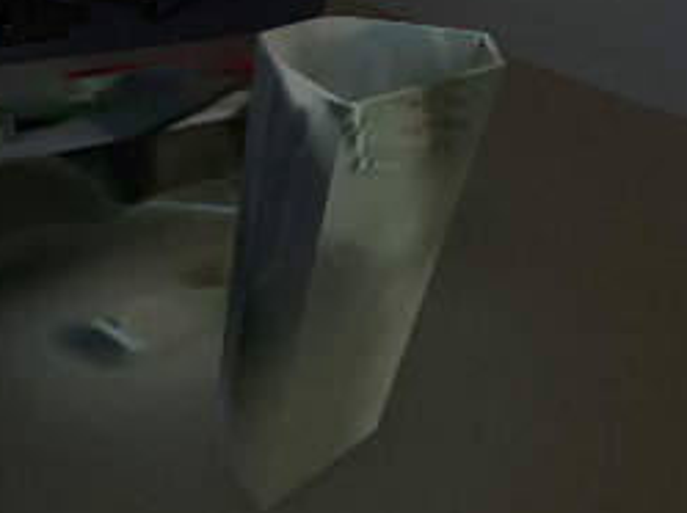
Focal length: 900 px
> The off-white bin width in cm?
It's about 14.3 cm across.
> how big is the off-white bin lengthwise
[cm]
31.6 cm, roughly.
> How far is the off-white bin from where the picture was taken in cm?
Roughly 54.3 cm.
